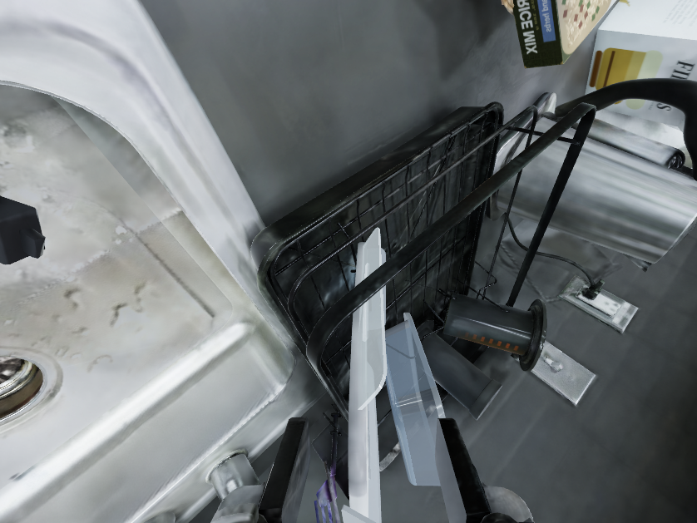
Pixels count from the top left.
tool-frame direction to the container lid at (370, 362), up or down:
up
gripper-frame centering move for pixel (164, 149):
left by 11.6 centimetres, then up by 11.4 centimetres
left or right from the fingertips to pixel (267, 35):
left
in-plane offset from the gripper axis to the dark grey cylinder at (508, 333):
right by 18.3 centimetres, then down by 10.3 centimetres
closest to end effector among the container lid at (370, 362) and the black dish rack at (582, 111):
the container lid
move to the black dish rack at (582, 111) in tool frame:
right by 16.3 centimetres, then up by 14.9 centimetres, then forward by 15.9 centimetres
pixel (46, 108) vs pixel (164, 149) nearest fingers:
pixel (164, 149)
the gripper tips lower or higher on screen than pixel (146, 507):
higher
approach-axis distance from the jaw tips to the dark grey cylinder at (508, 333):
28.4 centimetres
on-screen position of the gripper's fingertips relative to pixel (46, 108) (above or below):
below
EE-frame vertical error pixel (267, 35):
up by 17.9 centimetres
